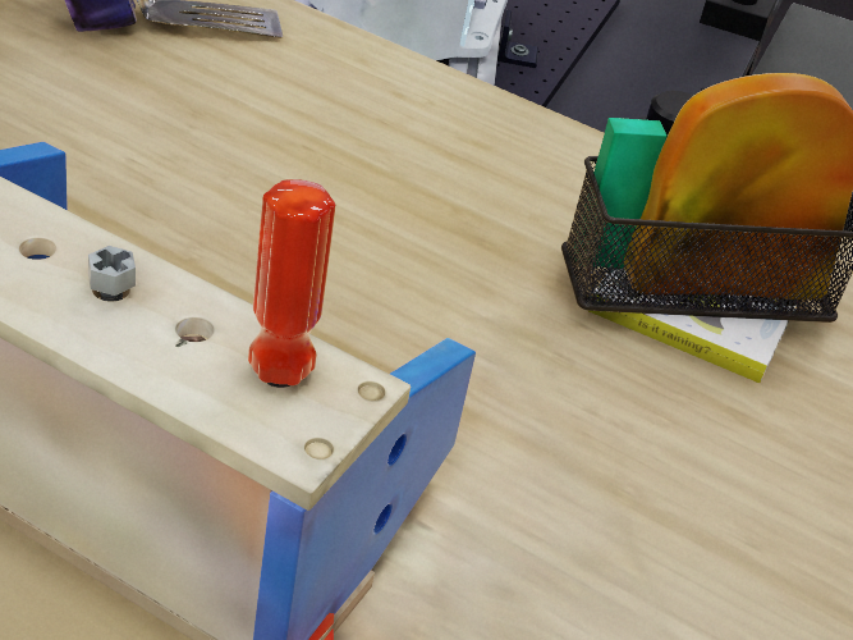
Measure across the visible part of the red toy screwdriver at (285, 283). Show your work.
Physical size ≈ 2.5 cm
Edge pixels: (255, 280), (324, 287)
Size in pixels = sqrt((324 - 255)^2 + (287 - 280)^2) = 69 px
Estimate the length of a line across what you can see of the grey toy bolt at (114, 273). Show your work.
Physical size ≈ 1.8 cm
Edge pixels: (88, 273), (135, 273)
Size in pixels = 135 - 88 = 47 px
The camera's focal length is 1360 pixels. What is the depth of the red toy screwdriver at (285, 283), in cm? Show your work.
Distance from the camera = focal length * physical size / size in pixels = 1360 * 2.5 / 69 = 49.3 cm
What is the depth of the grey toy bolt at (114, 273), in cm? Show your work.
Distance from the camera = focal length * physical size / size in pixels = 1360 * 1.8 / 47 = 52.1 cm
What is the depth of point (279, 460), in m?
0.483
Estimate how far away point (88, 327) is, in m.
0.526
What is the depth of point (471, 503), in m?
0.640
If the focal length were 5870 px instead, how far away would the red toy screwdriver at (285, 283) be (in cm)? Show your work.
Distance from the camera = focal length * physical size / size in pixels = 5870 * 2.5 / 69 = 212.7 cm
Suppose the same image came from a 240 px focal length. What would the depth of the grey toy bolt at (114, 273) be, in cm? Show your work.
Distance from the camera = focal length * physical size / size in pixels = 240 * 1.8 / 47 = 9.2 cm
